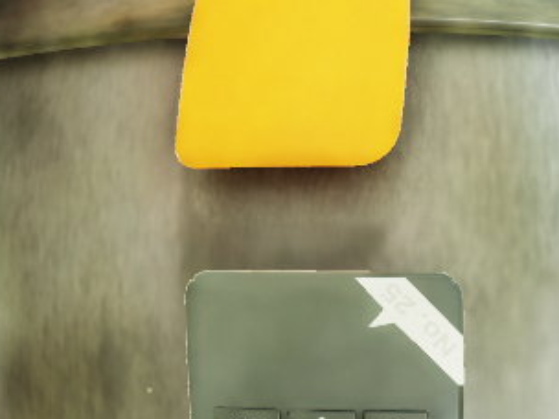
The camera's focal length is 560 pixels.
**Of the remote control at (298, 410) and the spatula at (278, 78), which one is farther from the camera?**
The spatula

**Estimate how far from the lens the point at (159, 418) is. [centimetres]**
Approximately 14.5 centimetres

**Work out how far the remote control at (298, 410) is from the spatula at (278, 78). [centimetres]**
Approximately 7.4 centimetres

